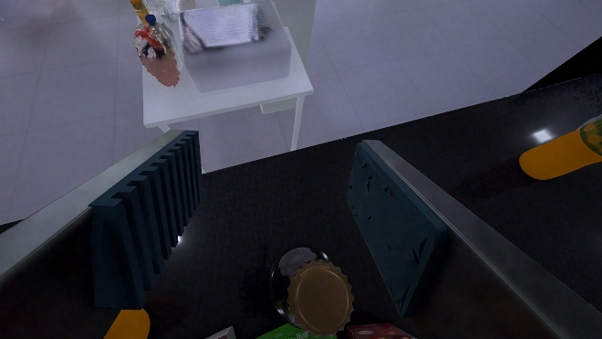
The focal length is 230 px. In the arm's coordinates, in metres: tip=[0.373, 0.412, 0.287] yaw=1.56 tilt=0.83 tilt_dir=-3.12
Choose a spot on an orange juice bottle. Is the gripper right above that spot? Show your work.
Orange juice bottle: at (550, 164)
Where the gripper would land: (277, 237)
Error right in the picture ≈ 0.354 m
Error up in the picture ≈ 0.097 m
Picture right, in the arm's axes = (cos(yaw), sin(yaw)) = (cos(1.56), sin(1.56)) = (0.011, 1.000)
Picture up, in the arm's axes = (-sin(yaw), cos(yaw)) = (-1.000, 0.011)
Move = error right × picture right + error up × picture up = 0.354 × (0.011, 1.000) + 0.097 × (-1.000, 0.011) = (-0.093, 0.355) m
New position = tip + move = (0.373, 0.412) + (-0.093, 0.355) = (0.280, 0.767) m
Distance to move = √((-0.093)² + 0.355²) = 0.367 m
Lined up (within 0.02 m)? 0.367 ≥ 0.02, so no
